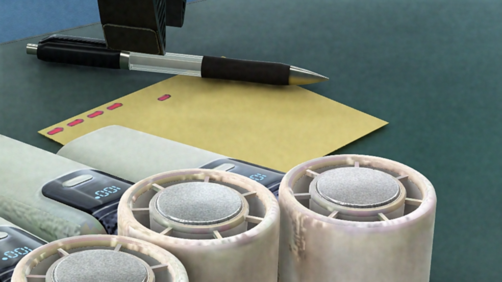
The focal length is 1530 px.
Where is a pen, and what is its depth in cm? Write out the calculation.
Location: (74, 47)
Endpoints: (27, 45), (325, 76)
Size in pixels = √((325 − 27)² + (76 − 45)²) = 300 px
Physical size ≈ 14.6 cm
Distance = focal length × physical size / size in pixels = 1530 × 14.6 / 300 = 74.5 cm
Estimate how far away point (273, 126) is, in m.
0.692
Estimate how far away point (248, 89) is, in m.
0.725
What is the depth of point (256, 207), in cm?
53.1
